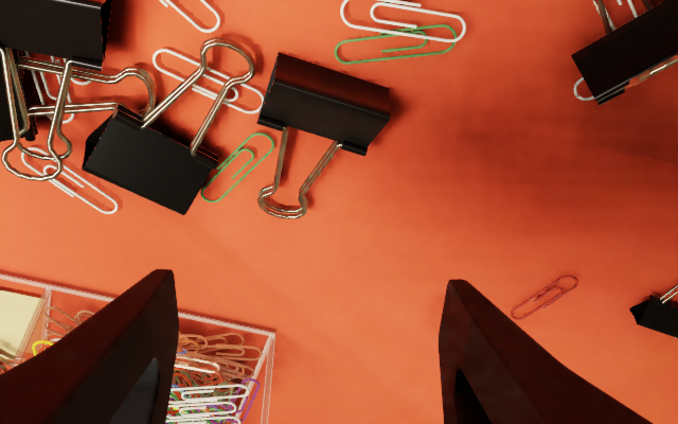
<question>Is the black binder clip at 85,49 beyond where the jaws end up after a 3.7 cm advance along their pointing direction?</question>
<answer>yep</answer>
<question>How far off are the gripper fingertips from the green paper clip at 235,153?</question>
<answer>roughly 9.2 cm</answer>
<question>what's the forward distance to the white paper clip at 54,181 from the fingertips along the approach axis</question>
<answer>I'd say 8.9 cm.</answer>
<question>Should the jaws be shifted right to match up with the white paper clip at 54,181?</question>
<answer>nope</answer>
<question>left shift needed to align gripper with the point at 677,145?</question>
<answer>nope</answer>
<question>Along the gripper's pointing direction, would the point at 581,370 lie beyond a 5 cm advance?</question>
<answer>yep</answer>
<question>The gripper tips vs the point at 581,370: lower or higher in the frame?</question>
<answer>In the frame, the gripper tips appear higher than the point at 581,370.</answer>
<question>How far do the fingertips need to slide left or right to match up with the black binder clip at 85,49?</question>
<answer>About 5.6 cm to the left.</answer>
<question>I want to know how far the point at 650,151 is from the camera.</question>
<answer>Around 20.3 cm.</answer>
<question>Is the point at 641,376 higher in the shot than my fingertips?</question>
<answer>Nope.</answer>
